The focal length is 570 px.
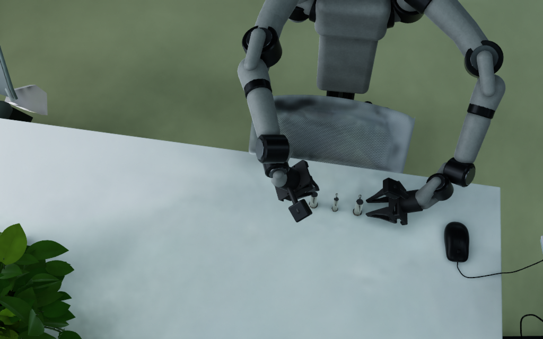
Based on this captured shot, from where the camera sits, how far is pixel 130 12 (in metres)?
2.95

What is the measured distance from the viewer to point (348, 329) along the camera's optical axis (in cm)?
140.0

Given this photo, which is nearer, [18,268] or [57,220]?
[18,268]

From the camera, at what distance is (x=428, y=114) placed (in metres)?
2.59

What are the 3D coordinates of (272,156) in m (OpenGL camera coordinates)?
(0.002, 0.028, -1.230)

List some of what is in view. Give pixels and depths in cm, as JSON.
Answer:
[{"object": "black computer mouse", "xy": [461, 245], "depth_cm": 146.6}]

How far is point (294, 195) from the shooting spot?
1.35 metres

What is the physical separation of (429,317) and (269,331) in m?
0.40

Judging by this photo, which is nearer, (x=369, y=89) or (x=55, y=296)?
(x=55, y=296)

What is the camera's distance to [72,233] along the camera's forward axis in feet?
5.07

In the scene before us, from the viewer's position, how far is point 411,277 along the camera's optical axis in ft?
4.79

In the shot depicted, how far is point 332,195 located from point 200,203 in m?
0.37

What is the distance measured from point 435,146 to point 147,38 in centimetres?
150.2

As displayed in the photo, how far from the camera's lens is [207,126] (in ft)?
8.50

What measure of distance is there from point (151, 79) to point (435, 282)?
5.817ft

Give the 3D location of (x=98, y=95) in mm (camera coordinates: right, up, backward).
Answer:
(-818, 353, -2694)

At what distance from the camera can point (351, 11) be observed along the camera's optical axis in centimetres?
149.3
